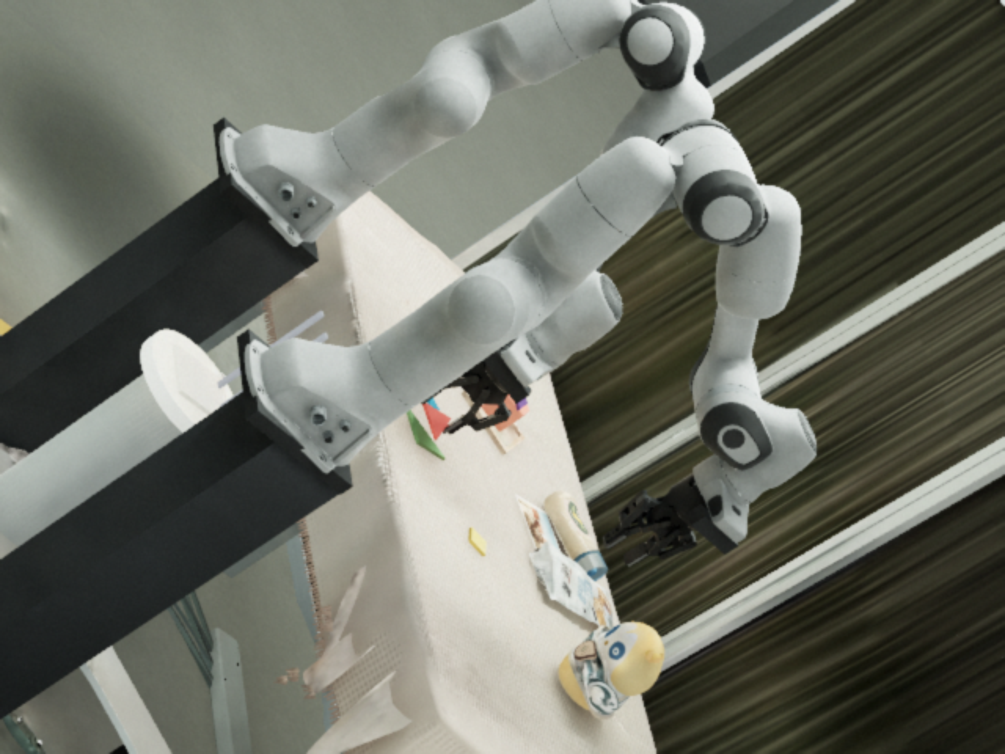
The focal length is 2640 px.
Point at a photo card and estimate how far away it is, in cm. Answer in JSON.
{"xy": [540, 534], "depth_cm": 424.9}
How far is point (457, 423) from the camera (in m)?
4.04
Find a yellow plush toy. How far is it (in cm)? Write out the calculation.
Location: (602, 687)
Endpoints: (573, 700), (654, 631)
Span in the image = √((654 - 573)² + (700 - 631)²) = 106 px
Actual span ≈ 16.0 cm
Depth = focal length × actual span / span in the image = 2640 × 16.0 / 106 = 398.5 cm
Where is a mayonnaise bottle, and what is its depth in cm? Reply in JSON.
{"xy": [573, 544], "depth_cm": 428.1}
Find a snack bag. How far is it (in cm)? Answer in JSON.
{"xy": [588, 597], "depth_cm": 418.4}
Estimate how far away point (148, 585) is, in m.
3.78
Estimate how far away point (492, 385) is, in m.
4.01
